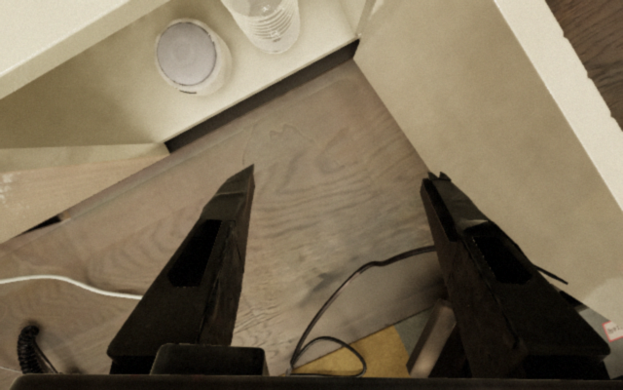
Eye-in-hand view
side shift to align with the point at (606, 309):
right 8.0 inches
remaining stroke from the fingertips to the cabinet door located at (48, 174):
4.5 inches
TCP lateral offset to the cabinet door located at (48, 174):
left 8.8 inches
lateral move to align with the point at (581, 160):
right 4.7 inches
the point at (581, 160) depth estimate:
6.2 inches
